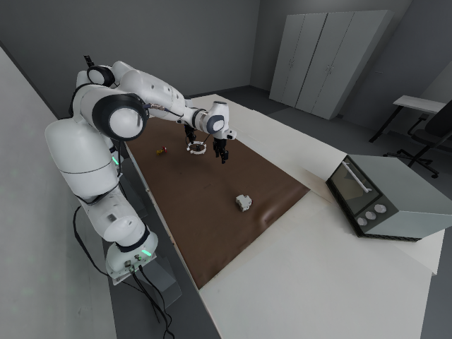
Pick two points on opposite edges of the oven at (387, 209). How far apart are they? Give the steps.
Real size ~ 42.6 cm
Edge pixels: (385, 239), (392, 157)
Size in the image = sqrt((392 - 385)**2 + (239 - 157)**2) = 82 px
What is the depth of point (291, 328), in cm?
47.6
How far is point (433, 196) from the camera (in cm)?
59.3
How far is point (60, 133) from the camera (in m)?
0.31
